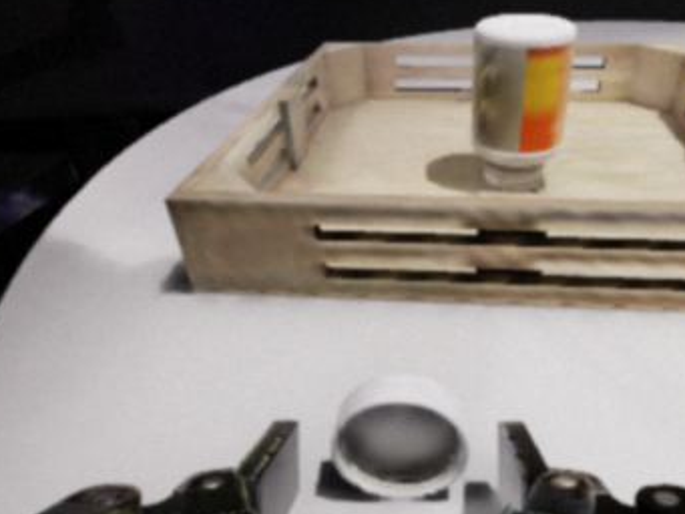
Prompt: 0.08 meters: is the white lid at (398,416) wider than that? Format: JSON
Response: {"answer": false}

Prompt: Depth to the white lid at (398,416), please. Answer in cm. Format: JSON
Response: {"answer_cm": 15.8}

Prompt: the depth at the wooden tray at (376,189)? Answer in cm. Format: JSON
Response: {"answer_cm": 32.8}

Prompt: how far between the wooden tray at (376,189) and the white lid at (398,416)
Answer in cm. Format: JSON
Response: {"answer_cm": 19.0}

